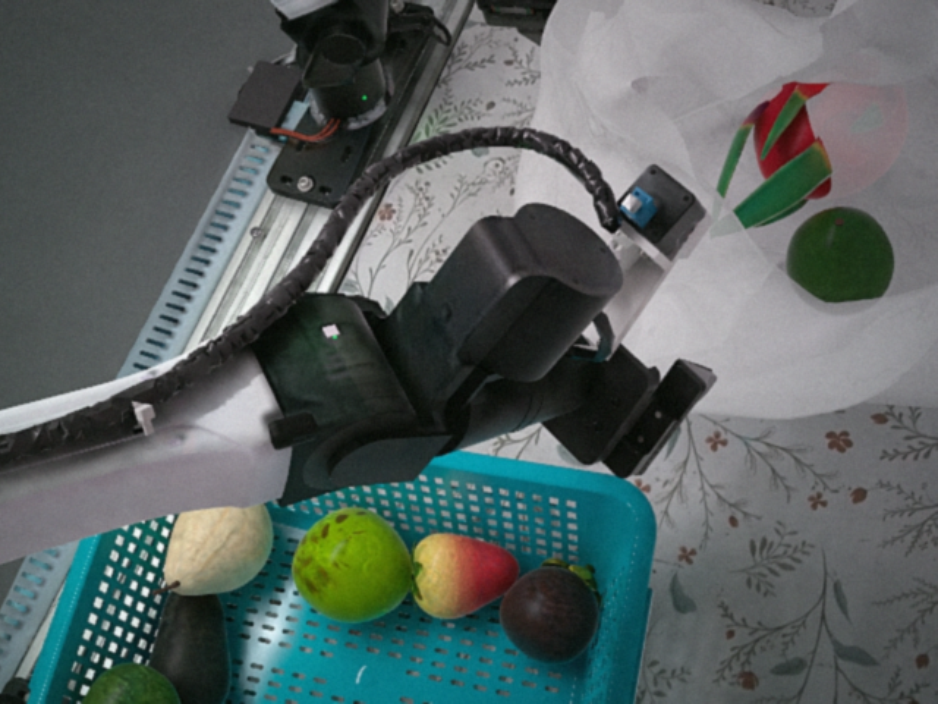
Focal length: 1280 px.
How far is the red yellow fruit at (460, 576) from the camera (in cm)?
85.7
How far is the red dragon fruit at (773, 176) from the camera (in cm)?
88.1
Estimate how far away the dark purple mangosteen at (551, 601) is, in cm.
81.7
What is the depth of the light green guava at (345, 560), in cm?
82.4
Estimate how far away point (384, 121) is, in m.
1.029
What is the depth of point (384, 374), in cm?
55.5
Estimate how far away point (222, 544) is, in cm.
84.2
